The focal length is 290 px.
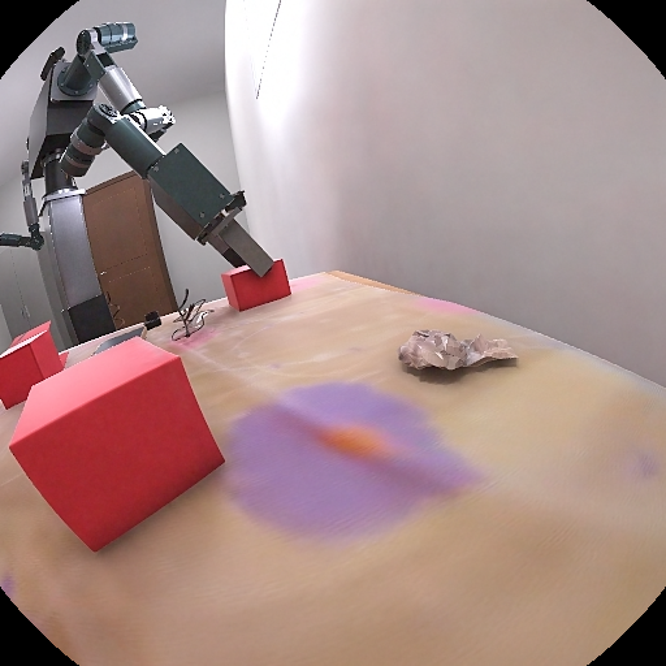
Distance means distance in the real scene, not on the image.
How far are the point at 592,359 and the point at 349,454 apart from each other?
13.1cm

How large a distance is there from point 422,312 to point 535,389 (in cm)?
11.9

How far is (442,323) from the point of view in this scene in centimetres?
18.6

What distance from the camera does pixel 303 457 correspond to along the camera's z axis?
3.76 inches

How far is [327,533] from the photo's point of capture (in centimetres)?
6.5

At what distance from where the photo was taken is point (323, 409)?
0.122m

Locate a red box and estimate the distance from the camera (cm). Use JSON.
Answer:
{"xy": [237, 282], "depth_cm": 31.1}

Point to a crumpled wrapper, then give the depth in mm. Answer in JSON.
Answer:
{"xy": [419, 357], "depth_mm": 128}

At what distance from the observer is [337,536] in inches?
2.51

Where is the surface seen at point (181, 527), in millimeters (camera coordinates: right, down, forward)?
(-48, 62, 68)

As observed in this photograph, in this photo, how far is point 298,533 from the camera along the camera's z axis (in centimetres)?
6.6

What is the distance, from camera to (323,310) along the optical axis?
0.865 ft

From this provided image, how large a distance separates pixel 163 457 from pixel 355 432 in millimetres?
69

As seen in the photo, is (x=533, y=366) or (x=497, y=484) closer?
(x=497, y=484)

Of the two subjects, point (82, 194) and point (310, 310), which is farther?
point (82, 194)

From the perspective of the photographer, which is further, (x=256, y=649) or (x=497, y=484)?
(x=497, y=484)

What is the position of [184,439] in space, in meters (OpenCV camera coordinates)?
(-0.050, 0.036, 0.084)

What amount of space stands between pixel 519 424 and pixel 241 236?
0.293 metres

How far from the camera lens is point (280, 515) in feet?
0.238
